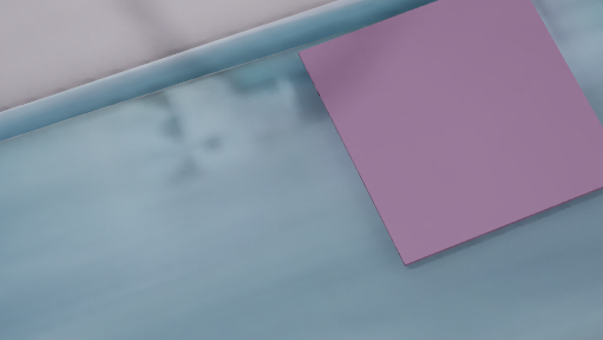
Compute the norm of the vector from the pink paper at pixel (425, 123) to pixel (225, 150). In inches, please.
1.9 inches
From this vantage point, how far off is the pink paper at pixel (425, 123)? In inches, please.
21.1 inches
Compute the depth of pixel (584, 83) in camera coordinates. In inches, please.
21.4 inches
